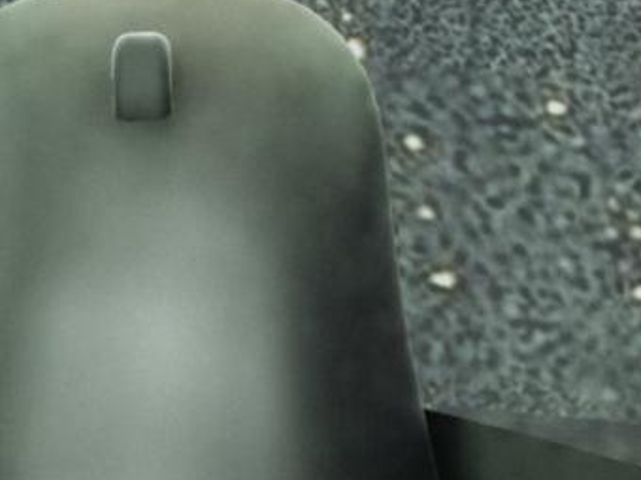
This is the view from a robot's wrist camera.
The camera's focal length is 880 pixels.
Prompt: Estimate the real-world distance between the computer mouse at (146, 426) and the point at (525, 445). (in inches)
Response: The straight-line distance between the computer mouse at (146, 426) and the point at (525, 445) is 1.4 inches.

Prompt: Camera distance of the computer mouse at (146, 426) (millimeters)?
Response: The camera sees the computer mouse at (146, 426) at a depth of 83 millimeters.

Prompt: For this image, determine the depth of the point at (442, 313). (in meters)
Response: The point at (442, 313) sits 0.276 meters from the camera.

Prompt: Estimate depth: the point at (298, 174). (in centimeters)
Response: From the lens, the point at (298, 174) is about 10.3 centimeters away.

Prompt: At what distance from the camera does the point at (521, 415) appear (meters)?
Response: In this image, the depth of the point at (521, 415) is roughly 0.096 meters.

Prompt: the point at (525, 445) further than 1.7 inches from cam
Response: Yes.

